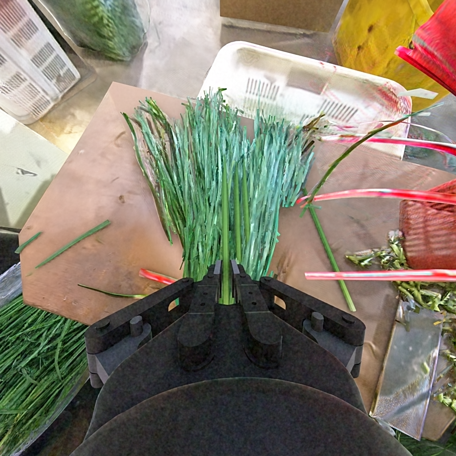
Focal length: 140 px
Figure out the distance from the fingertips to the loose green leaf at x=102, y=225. The loose green leaf at x=102, y=225 is located 0.227 m from the end effector's fingertips.
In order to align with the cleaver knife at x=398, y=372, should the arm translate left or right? Measured against the claw, the cleaver knife at x=398, y=372 lies right.
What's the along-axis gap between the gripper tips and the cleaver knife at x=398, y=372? Along the gripper's pointing direction, the cleaver knife at x=398, y=372 lies ahead of the fingertips by 0.023 m.
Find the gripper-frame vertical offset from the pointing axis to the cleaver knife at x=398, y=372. The tool-frame vertical offset from the gripper line to the cleaver knife at x=398, y=372 comes out to 0.168 m down.
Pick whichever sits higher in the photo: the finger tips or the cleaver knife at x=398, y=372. In the photo, the finger tips appear higher than the cleaver knife at x=398, y=372.
